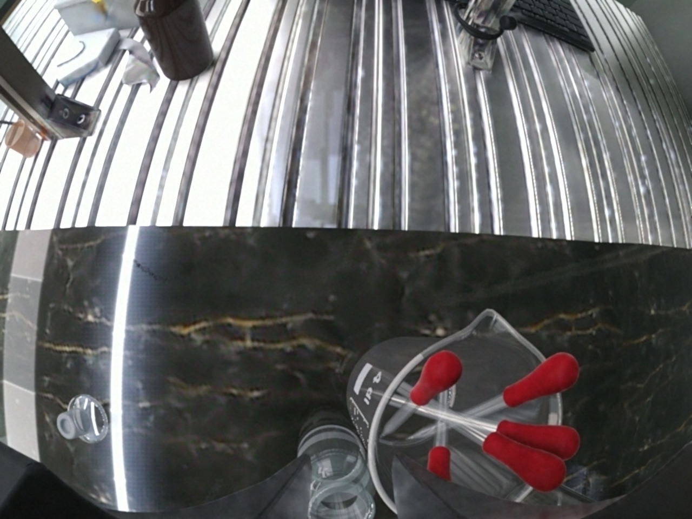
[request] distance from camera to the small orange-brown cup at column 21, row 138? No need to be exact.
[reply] Around 19 centimetres
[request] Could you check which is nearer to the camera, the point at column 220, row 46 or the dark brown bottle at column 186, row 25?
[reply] The dark brown bottle at column 186, row 25
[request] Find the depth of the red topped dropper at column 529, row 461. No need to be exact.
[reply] Around 9 centimetres
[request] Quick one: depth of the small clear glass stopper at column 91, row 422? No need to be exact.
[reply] Around 18 centimetres
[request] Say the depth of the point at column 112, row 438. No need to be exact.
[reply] Around 19 centimetres
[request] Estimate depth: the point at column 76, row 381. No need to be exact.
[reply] Around 19 centimetres
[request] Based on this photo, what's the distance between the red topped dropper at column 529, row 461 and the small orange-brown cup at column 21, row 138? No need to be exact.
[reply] Around 41 centimetres
